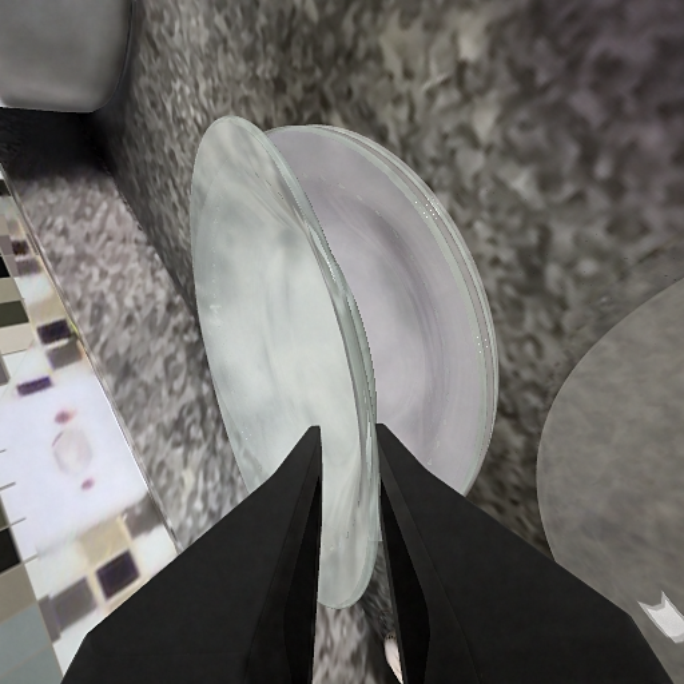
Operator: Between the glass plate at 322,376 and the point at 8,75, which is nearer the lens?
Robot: The glass plate at 322,376
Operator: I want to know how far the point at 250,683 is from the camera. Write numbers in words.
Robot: Thirty-eight millimetres
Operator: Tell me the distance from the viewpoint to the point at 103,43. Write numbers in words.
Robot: Three hundred twenty-six millimetres
